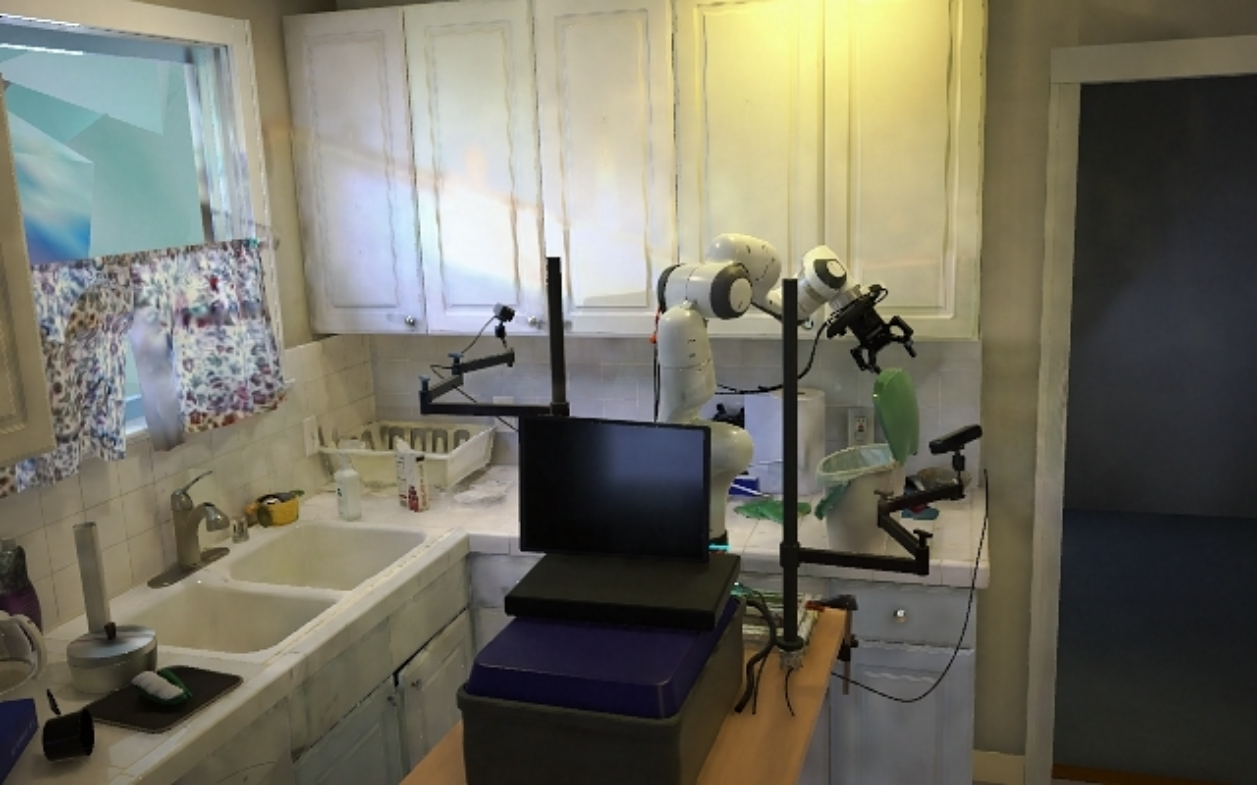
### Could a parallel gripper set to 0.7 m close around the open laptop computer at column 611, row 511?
yes

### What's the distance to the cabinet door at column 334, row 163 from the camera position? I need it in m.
approx. 3.17 m

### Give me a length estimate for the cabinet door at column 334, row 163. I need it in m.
approx. 0.91 m

